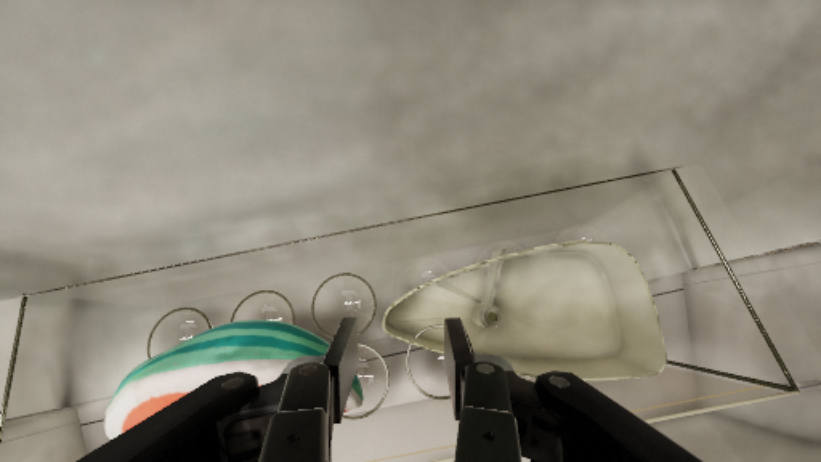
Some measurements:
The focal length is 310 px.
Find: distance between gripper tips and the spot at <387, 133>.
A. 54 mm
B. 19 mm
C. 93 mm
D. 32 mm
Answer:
C
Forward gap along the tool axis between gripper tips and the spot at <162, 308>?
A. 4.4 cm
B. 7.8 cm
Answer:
B
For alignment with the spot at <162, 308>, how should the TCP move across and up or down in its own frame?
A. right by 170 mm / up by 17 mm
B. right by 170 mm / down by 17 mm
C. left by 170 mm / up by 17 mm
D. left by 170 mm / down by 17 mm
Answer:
D
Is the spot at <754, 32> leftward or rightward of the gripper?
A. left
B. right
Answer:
B
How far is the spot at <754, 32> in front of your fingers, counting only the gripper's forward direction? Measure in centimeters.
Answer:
1.2 cm
